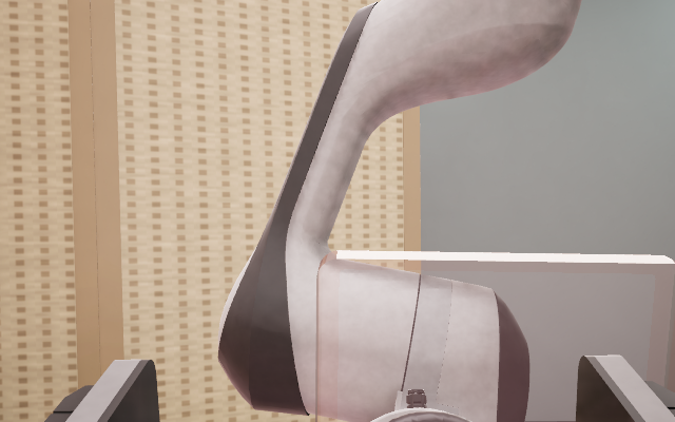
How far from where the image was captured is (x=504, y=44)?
44.5 centimetres

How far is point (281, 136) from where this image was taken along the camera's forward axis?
1.258 metres

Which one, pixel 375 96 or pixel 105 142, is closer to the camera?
pixel 375 96

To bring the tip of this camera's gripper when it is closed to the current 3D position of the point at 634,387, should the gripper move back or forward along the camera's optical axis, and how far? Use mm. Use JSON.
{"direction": "back", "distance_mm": 25}

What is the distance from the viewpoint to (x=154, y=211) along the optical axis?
1163mm

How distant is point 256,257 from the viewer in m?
0.448

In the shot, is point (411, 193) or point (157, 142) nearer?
point (157, 142)

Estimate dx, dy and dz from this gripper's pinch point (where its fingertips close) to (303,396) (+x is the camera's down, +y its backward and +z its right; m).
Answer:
(0.069, -0.283, -0.025)

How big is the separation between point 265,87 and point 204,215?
0.234 metres

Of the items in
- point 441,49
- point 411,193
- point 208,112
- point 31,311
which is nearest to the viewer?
point 441,49

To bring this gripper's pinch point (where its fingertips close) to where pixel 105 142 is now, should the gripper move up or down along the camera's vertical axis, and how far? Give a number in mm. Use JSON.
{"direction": "up", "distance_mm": 137}

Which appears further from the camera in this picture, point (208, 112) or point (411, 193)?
point (411, 193)

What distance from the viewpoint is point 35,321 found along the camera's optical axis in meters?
1.106

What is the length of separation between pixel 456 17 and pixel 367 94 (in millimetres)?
67

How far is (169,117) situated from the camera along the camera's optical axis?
3.859ft

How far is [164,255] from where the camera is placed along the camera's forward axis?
116.8 cm

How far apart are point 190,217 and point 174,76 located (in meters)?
0.220

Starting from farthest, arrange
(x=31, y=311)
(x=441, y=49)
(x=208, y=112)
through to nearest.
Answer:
1. (x=208, y=112)
2. (x=31, y=311)
3. (x=441, y=49)

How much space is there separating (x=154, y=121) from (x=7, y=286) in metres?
0.320

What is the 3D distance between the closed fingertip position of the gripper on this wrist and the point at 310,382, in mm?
283

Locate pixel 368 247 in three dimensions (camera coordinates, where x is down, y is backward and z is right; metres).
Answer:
(0.063, -1.324, 0.054)

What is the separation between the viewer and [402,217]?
1.355 meters

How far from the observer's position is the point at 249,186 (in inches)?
48.48

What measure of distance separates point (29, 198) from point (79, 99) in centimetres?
16.2

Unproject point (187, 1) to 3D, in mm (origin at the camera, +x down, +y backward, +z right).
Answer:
(-327, -1193, -235)

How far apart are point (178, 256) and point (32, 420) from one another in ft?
1.026

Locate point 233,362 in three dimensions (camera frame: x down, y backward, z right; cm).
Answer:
(8.7, -43.7, -5.9)
